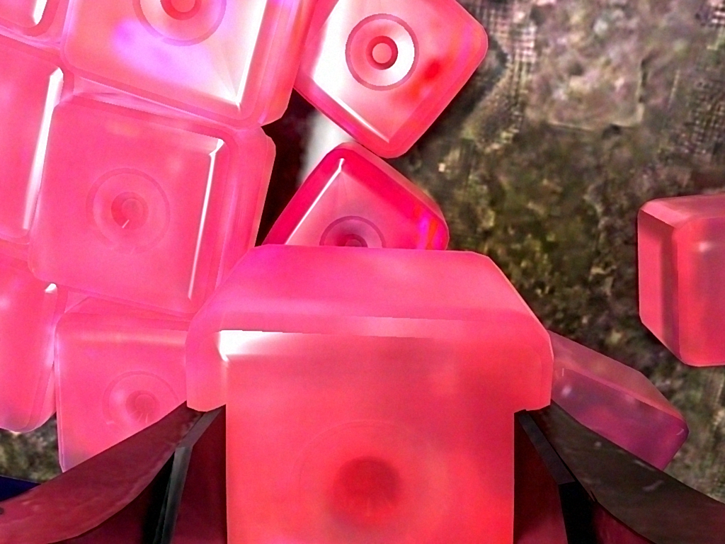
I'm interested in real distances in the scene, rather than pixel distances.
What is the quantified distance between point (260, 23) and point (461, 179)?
136mm

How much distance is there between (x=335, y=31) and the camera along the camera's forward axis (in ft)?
0.795

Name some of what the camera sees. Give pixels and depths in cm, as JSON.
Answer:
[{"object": "pink cube", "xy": [365, 382], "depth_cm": 11.1}]

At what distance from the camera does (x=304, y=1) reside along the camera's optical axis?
20.6 cm

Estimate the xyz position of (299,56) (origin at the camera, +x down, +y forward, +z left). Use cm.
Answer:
(-6.9, 23.4, 2.0)

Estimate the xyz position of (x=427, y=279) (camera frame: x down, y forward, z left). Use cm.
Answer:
(0.1, 13.1, -1.2)

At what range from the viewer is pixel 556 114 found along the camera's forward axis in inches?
11.75

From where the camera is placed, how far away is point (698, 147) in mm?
299

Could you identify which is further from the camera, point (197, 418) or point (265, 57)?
point (265, 57)

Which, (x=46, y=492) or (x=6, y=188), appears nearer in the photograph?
(x=46, y=492)

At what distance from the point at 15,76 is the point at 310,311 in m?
0.135

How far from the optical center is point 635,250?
12.23 inches

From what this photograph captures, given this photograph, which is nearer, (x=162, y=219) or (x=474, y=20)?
(x=162, y=219)

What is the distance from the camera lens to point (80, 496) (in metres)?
0.082

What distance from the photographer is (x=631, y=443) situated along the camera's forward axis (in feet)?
0.901

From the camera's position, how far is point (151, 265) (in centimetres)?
20.8

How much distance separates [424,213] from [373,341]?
0.153m

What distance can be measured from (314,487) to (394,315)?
1.22 inches
